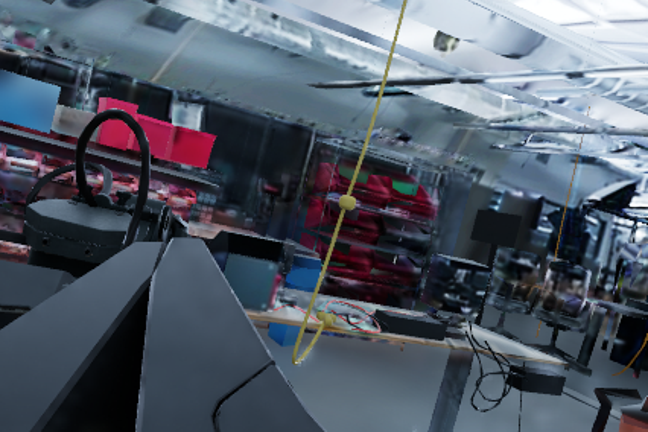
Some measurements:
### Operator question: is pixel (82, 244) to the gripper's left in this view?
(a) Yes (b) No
(a) Yes

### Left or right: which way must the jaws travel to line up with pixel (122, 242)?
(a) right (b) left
(b) left

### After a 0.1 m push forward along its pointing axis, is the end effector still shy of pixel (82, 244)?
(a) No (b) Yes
(b) Yes

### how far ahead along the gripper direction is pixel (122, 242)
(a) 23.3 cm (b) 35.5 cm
(a) 23.3 cm

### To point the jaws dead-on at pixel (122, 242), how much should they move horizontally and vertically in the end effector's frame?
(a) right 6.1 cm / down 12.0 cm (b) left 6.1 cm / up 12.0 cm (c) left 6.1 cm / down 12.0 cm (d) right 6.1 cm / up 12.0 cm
(c) left 6.1 cm / down 12.0 cm

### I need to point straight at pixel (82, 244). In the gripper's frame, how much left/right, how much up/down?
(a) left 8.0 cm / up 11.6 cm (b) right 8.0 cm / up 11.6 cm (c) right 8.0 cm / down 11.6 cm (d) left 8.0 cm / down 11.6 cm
(d) left 8.0 cm / down 11.6 cm

